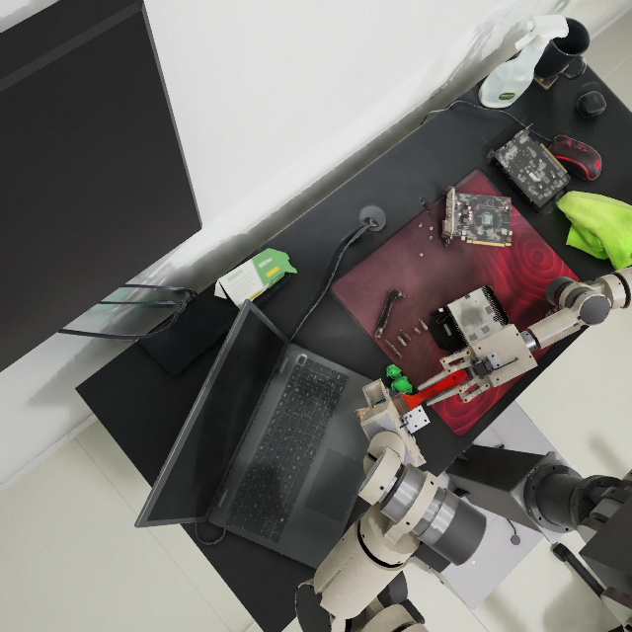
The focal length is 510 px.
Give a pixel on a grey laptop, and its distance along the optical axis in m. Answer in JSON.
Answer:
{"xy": [302, 405], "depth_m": 0.972}

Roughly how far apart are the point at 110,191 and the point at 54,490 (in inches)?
55.86

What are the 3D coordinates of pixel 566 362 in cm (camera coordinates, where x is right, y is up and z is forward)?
(92.6, -17.4, 188.0)

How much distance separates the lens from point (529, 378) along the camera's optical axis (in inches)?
41.69

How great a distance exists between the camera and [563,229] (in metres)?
1.134

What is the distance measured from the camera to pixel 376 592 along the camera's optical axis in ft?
1.839

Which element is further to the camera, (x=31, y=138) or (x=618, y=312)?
(x=618, y=312)

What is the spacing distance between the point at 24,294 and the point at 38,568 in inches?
54.05

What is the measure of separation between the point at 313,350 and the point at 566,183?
67.0cm

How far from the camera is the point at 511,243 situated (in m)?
1.108

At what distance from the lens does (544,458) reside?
1083 millimetres

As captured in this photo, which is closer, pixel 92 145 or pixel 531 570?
pixel 92 145

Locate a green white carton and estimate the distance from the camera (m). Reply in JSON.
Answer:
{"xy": [258, 272], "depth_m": 0.964}

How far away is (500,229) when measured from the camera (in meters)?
1.106

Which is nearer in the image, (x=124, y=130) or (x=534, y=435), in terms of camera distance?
(x=124, y=130)

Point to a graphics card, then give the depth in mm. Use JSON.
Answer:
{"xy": [531, 175], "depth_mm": 1109}

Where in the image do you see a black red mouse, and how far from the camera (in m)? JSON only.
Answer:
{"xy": [573, 155], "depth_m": 1.137}

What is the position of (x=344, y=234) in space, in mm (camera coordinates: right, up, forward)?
(59, 171, 1068)

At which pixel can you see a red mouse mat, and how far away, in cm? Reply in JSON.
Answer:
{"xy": [525, 276], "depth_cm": 109.7}

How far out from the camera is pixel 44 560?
1552 mm

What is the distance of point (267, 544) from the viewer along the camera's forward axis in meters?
0.920

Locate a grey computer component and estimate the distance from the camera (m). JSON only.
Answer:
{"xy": [478, 215], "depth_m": 1.104}

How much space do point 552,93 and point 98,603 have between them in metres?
1.891
